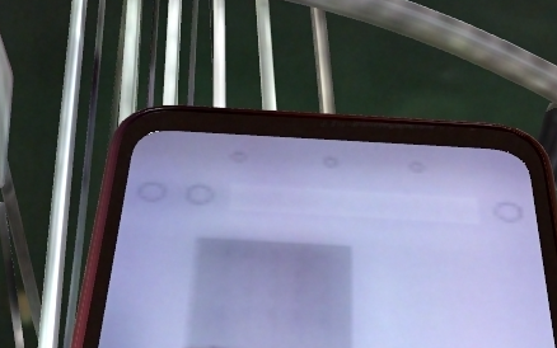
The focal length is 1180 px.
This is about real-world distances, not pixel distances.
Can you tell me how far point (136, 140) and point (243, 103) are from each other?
1.40 meters

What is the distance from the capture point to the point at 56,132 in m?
1.56

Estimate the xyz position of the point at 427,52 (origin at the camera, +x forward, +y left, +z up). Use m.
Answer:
(1.695, -0.214, 0.174)

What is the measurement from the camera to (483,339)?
18.1cm

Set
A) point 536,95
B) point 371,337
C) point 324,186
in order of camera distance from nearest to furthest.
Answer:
1. point 371,337
2. point 324,186
3. point 536,95

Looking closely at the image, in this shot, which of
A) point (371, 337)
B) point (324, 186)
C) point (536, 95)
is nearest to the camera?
point (371, 337)

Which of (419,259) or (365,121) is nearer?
(419,259)

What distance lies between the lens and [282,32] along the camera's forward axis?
1.72 meters

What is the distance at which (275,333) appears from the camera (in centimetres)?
18.0

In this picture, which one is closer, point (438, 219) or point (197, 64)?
point (438, 219)

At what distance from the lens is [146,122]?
0.21m

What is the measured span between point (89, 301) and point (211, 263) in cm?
2.1

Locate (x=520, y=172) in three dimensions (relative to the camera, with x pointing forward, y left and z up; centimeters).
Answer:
(20.7, -4.3, 0.0)

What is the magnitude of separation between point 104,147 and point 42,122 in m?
0.10

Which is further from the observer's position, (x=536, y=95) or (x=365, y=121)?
(x=536, y=95)

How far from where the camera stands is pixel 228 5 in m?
1.76

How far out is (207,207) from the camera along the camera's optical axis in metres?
0.20

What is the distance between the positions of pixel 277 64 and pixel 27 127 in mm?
361

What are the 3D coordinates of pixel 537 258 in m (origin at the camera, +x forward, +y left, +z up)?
(0.193, -0.043, -0.014)

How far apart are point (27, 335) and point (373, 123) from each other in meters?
1.17

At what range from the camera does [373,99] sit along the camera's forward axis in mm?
1622

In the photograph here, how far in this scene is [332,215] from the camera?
198 mm

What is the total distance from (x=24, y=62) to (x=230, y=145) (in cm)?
149.5
